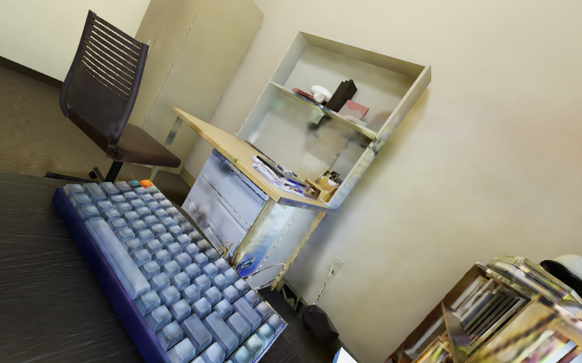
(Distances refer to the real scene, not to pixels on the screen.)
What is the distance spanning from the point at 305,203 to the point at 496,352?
2.540ft

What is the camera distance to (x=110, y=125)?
1023 mm

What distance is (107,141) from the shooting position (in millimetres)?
1093

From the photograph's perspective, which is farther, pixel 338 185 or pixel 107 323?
pixel 338 185

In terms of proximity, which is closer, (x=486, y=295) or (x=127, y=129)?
(x=486, y=295)

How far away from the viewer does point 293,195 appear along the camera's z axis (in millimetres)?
1181

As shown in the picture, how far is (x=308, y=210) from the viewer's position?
4.895ft

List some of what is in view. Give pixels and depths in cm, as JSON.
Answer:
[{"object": "keyboard", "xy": [210, 338], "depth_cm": 20.6}, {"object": "office chair", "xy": [107, 107], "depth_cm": 101.7}]

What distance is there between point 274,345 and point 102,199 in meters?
0.292

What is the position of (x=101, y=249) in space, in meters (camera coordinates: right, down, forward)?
(-0.204, 0.073, 0.229)

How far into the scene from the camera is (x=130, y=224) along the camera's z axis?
0.891ft

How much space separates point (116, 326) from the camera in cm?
19.9

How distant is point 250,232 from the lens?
1.074 m

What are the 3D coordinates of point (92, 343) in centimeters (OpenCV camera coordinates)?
(-16.7, 13.6, 17.7)

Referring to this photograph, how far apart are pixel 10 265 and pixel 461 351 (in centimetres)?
106.8

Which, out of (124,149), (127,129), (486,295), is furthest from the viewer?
(127,129)

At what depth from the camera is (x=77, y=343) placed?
0.557 ft

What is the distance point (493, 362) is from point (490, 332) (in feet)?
0.594
